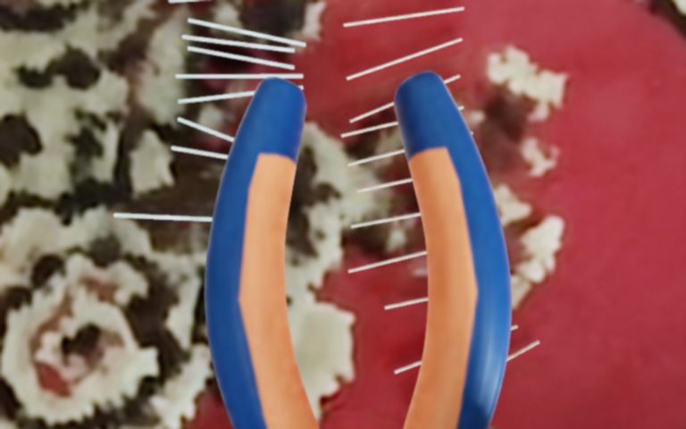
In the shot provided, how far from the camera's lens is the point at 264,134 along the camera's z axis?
85 millimetres

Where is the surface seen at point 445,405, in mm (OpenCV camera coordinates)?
(18, 34, 79)

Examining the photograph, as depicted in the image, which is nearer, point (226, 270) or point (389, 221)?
point (226, 270)

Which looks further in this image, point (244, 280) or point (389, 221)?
point (389, 221)

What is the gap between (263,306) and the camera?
0.081 m

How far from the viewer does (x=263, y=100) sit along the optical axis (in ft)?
0.283

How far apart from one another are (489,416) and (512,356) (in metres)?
0.057

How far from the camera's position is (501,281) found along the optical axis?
0.265ft

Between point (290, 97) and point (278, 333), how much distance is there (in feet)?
0.147

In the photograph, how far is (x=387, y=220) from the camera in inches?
5.28

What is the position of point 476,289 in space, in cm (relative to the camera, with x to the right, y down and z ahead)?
(2.4, 1.3, 8.0)

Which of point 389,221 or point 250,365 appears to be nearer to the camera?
point 250,365

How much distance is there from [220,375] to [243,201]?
0.104ft

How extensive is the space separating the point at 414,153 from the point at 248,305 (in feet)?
0.140

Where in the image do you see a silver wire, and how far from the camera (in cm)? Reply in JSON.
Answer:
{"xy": [261, 36], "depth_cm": 13.8}

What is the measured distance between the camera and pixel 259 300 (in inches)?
3.20

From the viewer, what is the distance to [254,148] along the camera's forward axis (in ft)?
0.276

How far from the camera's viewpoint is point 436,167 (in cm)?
8.4
